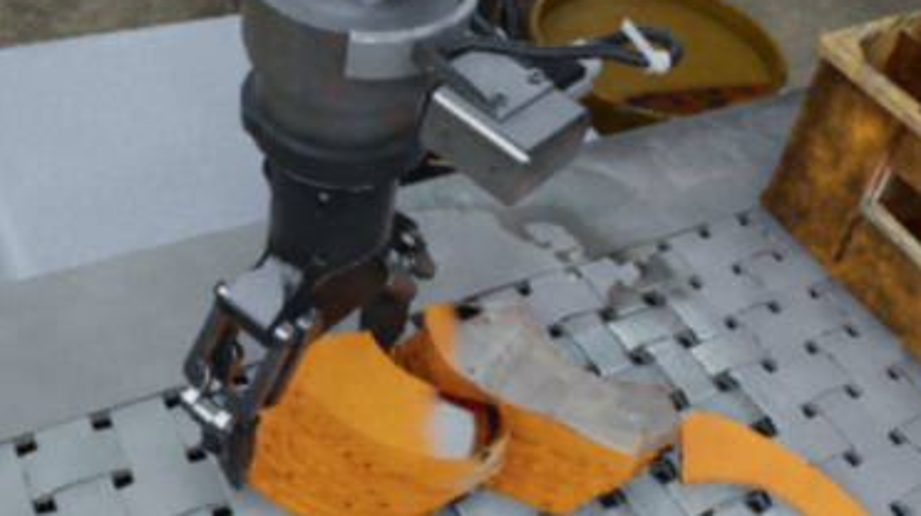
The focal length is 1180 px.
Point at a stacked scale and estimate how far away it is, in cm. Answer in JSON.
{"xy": [537, 373], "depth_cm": 55.6}
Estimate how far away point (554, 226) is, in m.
0.708
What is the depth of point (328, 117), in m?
0.406
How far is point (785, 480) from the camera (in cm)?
58.2
